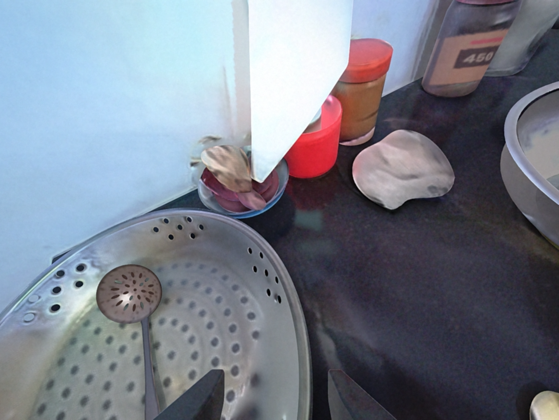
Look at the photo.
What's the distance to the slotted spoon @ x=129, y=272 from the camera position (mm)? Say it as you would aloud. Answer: two hundred thirty-eight millimetres
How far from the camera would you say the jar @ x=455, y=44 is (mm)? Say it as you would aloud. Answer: three hundred eighteen millimetres
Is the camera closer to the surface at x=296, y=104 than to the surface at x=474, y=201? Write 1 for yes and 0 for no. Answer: 1
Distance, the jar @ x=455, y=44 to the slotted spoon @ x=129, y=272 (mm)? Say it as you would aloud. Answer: five hundred twenty-three millimetres
